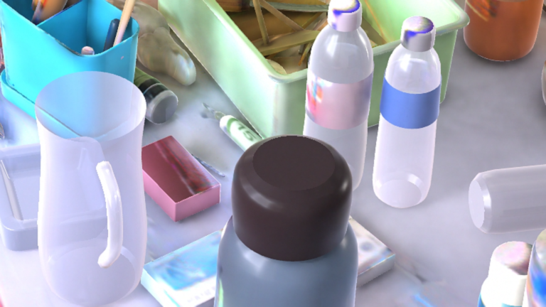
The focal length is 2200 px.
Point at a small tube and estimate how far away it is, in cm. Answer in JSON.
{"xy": [244, 134], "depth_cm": 227.8}
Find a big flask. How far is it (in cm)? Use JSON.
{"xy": [293, 187], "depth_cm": 188.9}
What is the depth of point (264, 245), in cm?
191.4
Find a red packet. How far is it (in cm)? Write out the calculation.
Location: (181, 197)
Endpoints: (154, 201), (196, 159)
Size in the image = sqrt((196 - 154)^2 + (201 - 159)^2) = 59 px
Real size ≈ 6.1 cm
Distance = focal length * real size / size in the image = 2200 * 6.1 / 59 = 227.5 cm
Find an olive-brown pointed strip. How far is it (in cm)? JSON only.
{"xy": [295, 38], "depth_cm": 237.2}
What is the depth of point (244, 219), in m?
1.911
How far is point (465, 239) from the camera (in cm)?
219.7
